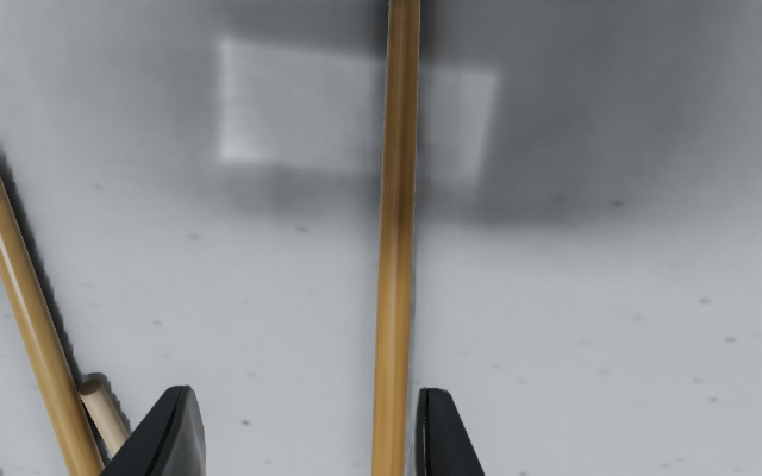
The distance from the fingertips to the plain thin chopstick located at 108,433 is 69 mm.
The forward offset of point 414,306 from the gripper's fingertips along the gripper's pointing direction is 33 mm.
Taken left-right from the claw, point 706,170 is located 61 mm right.
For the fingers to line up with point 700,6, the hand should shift 55 mm right.
